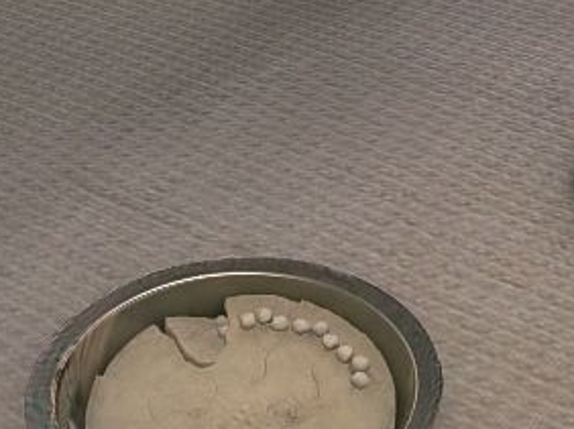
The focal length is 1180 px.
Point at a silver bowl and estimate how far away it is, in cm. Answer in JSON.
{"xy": [186, 285], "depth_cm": 43.6}
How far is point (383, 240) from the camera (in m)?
0.509
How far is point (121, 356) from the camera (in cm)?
42.4
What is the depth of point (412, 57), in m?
0.620
